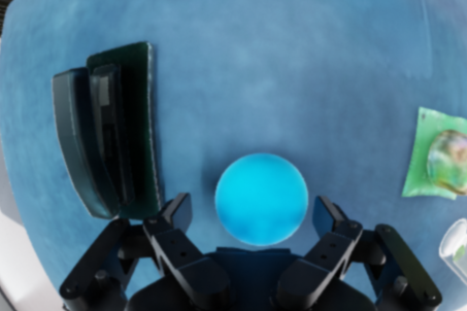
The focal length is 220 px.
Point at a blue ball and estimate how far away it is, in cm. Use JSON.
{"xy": [278, 194], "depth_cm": 11.9}
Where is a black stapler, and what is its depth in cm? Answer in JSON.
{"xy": [88, 161], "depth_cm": 11.5}
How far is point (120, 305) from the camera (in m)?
0.06
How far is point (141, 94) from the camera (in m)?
0.15
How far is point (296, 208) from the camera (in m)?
0.12
